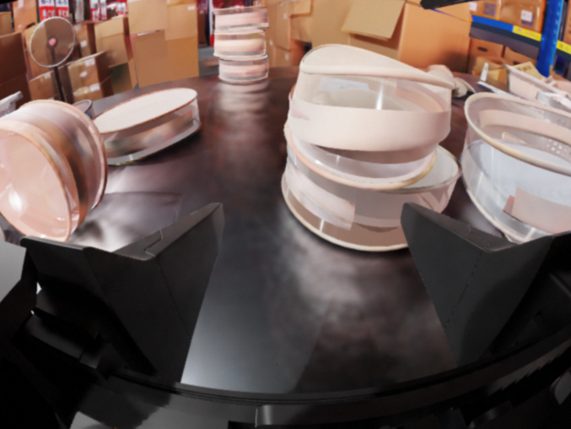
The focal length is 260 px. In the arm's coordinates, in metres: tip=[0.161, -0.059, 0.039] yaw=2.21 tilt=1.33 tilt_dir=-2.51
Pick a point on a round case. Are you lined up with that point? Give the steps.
Round case: pixel (37, 171)
Where the gripper would land if lowered vertically: (306, 303)
Offset right in the picture ≈ -0.205 m
Offset up in the picture ≈ 0.031 m
Picture right, in the arm's axes = (cos(yaw), sin(yaw)) = (cos(2.21), sin(2.21)) = (-0.597, 0.803)
Picture up, in the arm's axes = (-sin(yaw), cos(yaw)) = (-0.803, -0.597)
Move = offset right × picture right + offset up × picture up = -0.205 × (-0.597, 0.803) + 0.031 × (-0.803, -0.597) = (0.097, -0.183) m
Goal = tip + move = (0.161, -0.059) + (0.097, -0.183) = (0.258, -0.242) m
Length of the move = √(0.097² + (-0.183)²) = 0.207 m
Lined up (within 0.02 m)? 0.207 ≥ 0.02, so no
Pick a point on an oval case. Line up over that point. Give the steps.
Oval case: pixel (145, 116)
Where the gripper would land if lowered vertically: (306, 303)
Offset right in the picture ≈ -0.194 m
Offset up in the picture ≈ 0.195 m
Picture right, in the arm's axes = (cos(yaw), sin(yaw)) = (cos(2.21), sin(2.21)) = (-0.597, 0.803)
Picture up, in the arm's axes = (-sin(yaw), cos(yaw)) = (-0.803, -0.597)
Move = offset right × picture right + offset up × picture up = -0.194 × (-0.597, 0.803) + 0.195 × (-0.803, -0.597) = (-0.041, -0.272) m
Goal = tip + move = (0.161, -0.059) + (-0.041, -0.272) = (0.120, -0.331) m
Length of the move = √((-0.041)² + (-0.272)²) = 0.275 m
Lined up before moving (within 0.02 m)? 0.275 ≥ 0.02, so no
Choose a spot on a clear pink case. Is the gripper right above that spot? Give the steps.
Clear pink case: pixel (404, 122)
Where the gripper would land if lowered vertically: (306, 303)
Offset right in the picture ≈ 0.049 m
Offset up in the picture ≈ 0.039 m
Picture right, in the arm's axes = (cos(yaw), sin(yaw)) = (cos(2.21), sin(2.21)) = (-0.597, 0.803)
Picture up, in the arm's axes = (-sin(yaw), cos(yaw)) = (-0.803, -0.597)
Move = offset right × picture right + offset up × picture up = 0.049 × (-0.597, 0.803) + 0.039 × (-0.803, -0.597) = (-0.061, 0.016) m
Goal = tip + move = (0.161, -0.059) + (-0.061, 0.016) = (0.100, -0.043) m
Length of the move = √((-0.061)² + 0.016²) = 0.063 m
Lined up (within 0.02 m)? 0.063 ≥ 0.02, so no
